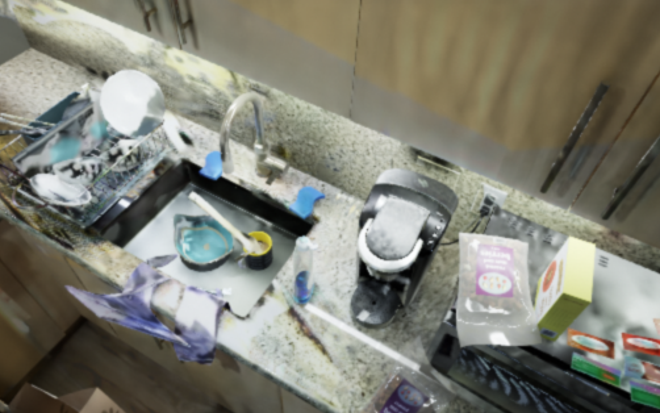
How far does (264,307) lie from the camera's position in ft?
4.327

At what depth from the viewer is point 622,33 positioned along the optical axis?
1.945ft

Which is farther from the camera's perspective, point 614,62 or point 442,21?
point 442,21

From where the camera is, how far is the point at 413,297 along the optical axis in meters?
1.335

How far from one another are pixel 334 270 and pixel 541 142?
763 millimetres

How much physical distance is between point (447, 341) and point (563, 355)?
8.52 inches

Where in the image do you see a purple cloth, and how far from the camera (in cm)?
(204, 315), 128.9 cm

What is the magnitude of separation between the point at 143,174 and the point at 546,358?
48.07 inches

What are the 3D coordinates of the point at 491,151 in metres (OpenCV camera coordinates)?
(0.257, -0.087, 0.807)

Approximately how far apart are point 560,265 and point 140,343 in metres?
1.546

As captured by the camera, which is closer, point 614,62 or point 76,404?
point 614,62

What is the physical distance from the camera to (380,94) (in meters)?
0.842

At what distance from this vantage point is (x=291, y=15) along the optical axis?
825 mm

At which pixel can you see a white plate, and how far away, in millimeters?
(138, 101), 1545 millimeters

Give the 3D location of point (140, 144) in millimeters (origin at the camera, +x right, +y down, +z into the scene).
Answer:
(-559, -183, 1490)

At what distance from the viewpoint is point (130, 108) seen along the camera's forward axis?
155.0 centimetres

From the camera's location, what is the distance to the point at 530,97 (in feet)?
2.325

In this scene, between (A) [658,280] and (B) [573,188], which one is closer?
(B) [573,188]

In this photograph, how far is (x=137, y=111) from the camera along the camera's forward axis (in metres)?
1.553

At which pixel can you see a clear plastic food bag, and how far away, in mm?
(498,276), 1008 mm
